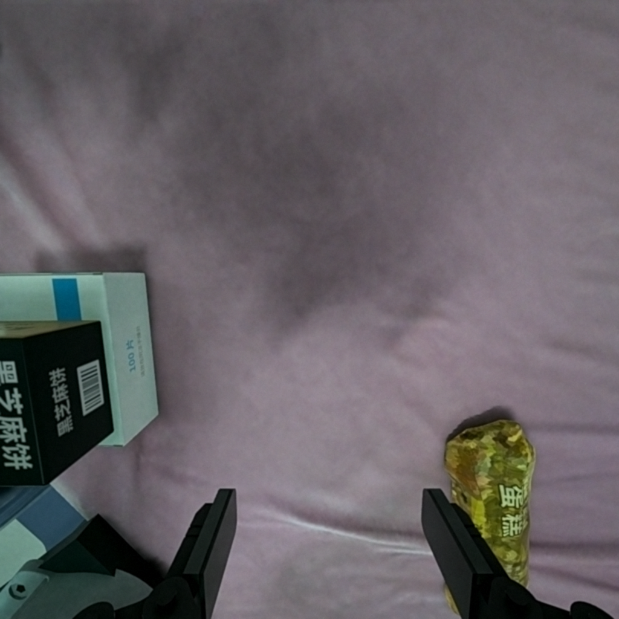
Question: How far to go forward till I'm level with the white box at (129, 384)? Answer in a sentence.
Answer: The approach-axis offset between the TCP and the white box at (129, 384) is 3.2 inches.

Question: How far are you from the point at (481, 51)? Measure from the fingertips. Answer in a sentence.
Answer: The distance separating the point at (481, 51) from the fingertips is 12.9 inches.

Question: How far must the fingertips go to be at the point at (291, 307)? Answer in a sentence.
Answer: The distance from the fingertips to the point at (291, 307) is 5.6 inches.

Question: In this camera frame, is the white box at (129, 384) above or below where the gripper is pointing, i.e. should it move up or down? Answer in a sentence.
Answer: In the wrist camera frame, the gripper points at the white box at (129, 384) by going up.

Question: Compute the lateral displacement of the white box at (129, 384) from the center of the fingertips. Answer in a sentence.
Answer: Laterally, the white box at (129, 384) lies away from the gripper tips by 5.8 inches to the left.

Question: how far are the fingertips from the point at (77, 537)? Answer in a sentence.
Answer: The point at (77, 537) is located 10.3 inches from the end effector's fingertips.

